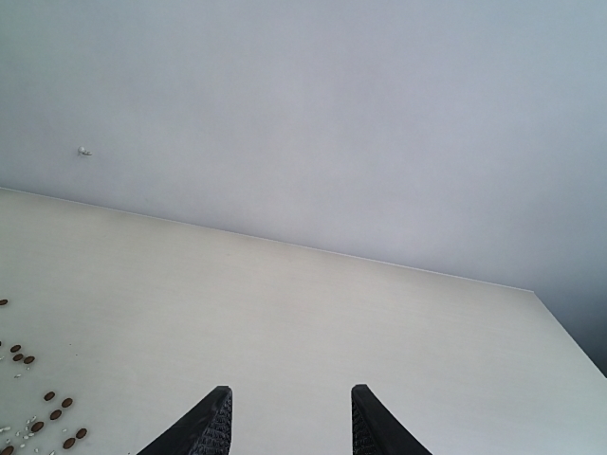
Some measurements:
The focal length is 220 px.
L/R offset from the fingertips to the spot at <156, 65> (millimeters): left 196
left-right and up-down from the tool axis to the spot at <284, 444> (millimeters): left 15, down 146
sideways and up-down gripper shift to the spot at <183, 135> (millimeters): left 188, up 229
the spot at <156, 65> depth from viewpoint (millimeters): 297
